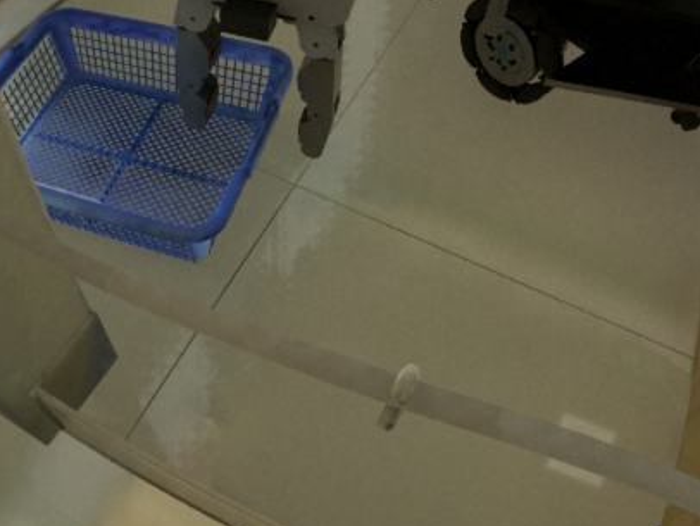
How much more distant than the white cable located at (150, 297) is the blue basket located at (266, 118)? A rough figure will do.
In this image, the blue basket located at (266, 118) is behind the white cable located at (150, 297) by roughly 47 centimetres.

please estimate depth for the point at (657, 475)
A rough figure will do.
The picture puts the point at (657, 475) at a depth of 17 centimetres.

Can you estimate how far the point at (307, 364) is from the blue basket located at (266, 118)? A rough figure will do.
Between the blue basket located at (266, 118) and the point at (307, 364), the distance is 53 centimetres.

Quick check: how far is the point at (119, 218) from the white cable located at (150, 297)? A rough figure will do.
The direct distance between the point at (119, 218) and the white cable located at (150, 297) works out to 40 centimetres.

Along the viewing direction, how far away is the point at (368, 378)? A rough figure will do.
The distance from the camera to the point at (368, 378) is 19 centimetres.

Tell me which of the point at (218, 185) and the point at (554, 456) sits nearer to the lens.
In the depth comparison of the point at (218, 185) and the point at (554, 456), the closer one is the point at (554, 456).

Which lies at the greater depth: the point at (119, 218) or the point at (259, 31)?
Between the point at (119, 218) and the point at (259, 31), the greater distance from the camera belongs to the point at (119, 218).

